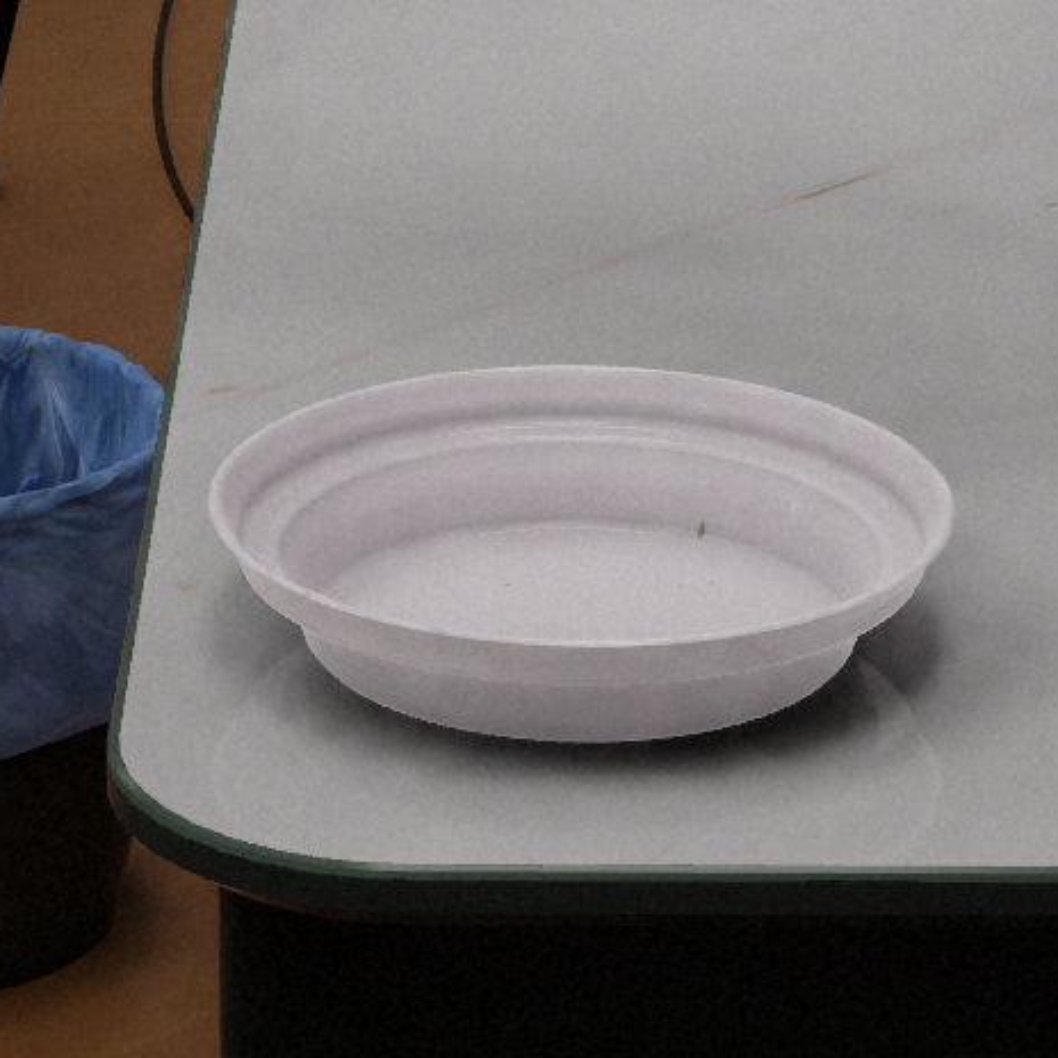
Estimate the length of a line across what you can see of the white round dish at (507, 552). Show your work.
Physical span ≈ 8.7 cm
Edge pixels: (235, 552), (938, 552)
Span in the image = 938 - 235 = 703 px
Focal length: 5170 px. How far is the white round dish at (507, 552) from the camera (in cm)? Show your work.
Depth = focal length × physical span / span in the image = 5170 × 8.7 / 703 = 64.0 cm
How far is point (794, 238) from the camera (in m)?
0.786
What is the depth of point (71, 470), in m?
2.262
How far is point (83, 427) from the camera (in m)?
2.248
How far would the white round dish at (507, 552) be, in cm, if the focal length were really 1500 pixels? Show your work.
Depth = focal length × physical span / span in the image = 1500 × 8.7 / 703 = 18.6 cm
